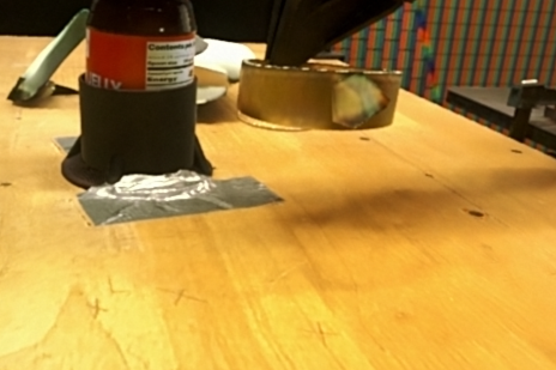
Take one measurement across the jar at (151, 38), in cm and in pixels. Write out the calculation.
Actual size ≈ 6.9 cm
Edges: (86, 36), (195, 41)
Apparent size = √((195 − 86)² + (41 − 36)²) = 109 px
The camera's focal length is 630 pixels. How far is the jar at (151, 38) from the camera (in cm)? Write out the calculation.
Distance from the camera = focal length × actual size ÷ apparent size = 630 × 6.9 ÷ 109 = 39.9 cm
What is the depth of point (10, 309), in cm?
27.0
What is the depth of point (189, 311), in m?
0.28
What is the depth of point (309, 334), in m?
0.27
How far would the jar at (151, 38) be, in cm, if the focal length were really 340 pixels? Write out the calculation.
Distance from the camera = focal length × actual size ÷ apparent size = 340 × 6.9 ÷ 109 = 21.5 cm
